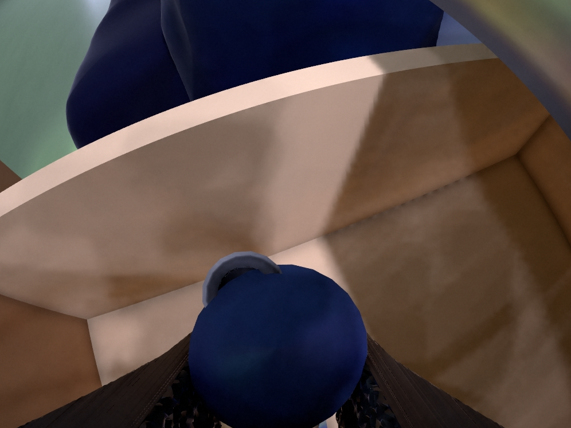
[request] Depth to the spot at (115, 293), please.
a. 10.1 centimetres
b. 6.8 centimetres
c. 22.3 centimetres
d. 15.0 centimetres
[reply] d
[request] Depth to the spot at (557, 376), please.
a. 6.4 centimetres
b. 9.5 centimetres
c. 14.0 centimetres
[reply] c
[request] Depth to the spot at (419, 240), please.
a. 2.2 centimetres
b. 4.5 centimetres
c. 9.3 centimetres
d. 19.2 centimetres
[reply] d
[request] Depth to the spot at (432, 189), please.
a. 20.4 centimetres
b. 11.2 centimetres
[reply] a
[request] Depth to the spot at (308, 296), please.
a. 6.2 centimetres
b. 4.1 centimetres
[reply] a
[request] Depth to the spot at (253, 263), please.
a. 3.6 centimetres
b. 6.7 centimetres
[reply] b
